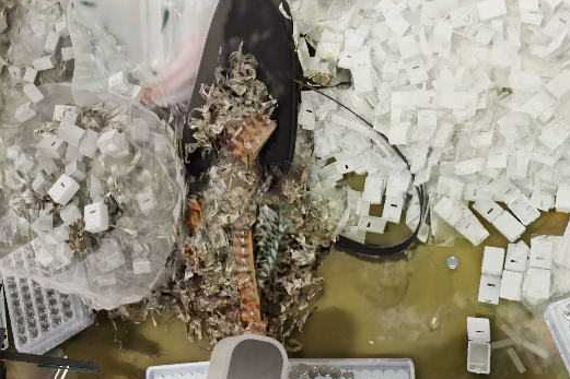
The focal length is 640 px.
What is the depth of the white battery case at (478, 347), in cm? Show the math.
Actual span ~ 5.1 cm
Opposite edges: (478, 318), (478, 373)
Span in pixels = 373 - 318 = 55 px
Depth = focal length * actual span / span in pixels = 640 * 5.1 / 55 = 59.3 cm
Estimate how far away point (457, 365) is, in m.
0.592
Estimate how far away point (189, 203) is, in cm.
69.9
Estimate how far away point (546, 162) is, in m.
0.598
